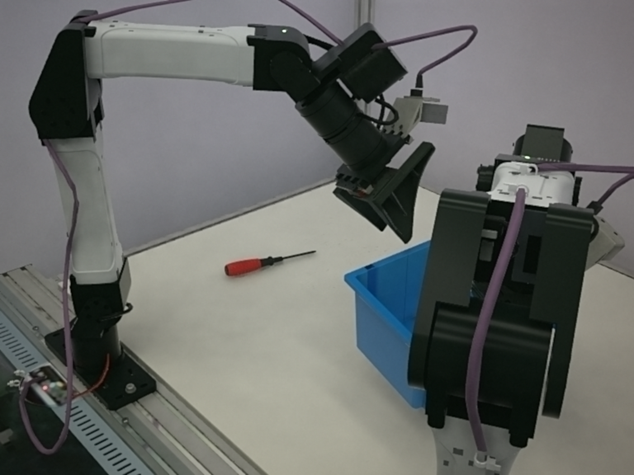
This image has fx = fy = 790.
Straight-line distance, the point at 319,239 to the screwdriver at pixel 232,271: 0.194 m.
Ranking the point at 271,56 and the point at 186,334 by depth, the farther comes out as the point at 186,334.
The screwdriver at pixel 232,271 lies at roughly 1.257 m from the camera.
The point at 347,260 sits 1.320 m from the camera.
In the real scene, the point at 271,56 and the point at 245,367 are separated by 0.429 m, point to point.
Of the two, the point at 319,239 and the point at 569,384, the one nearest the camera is the point at 569,384.
